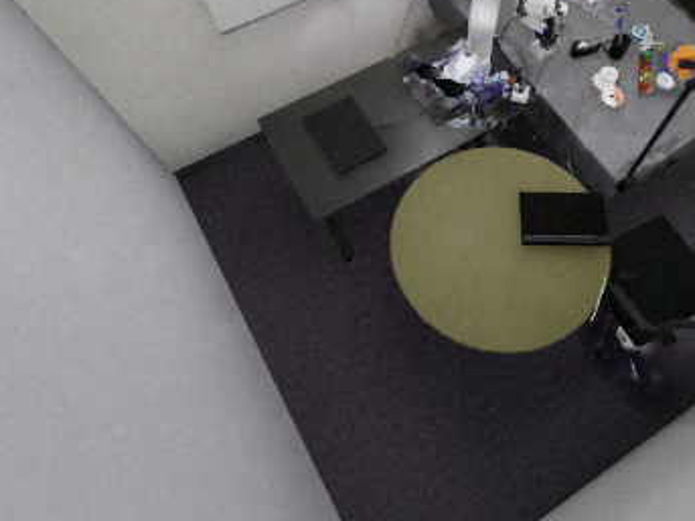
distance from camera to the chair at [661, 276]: 2.24 meters
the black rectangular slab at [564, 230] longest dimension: 0.35 meters
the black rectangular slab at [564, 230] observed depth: 2.04 meters
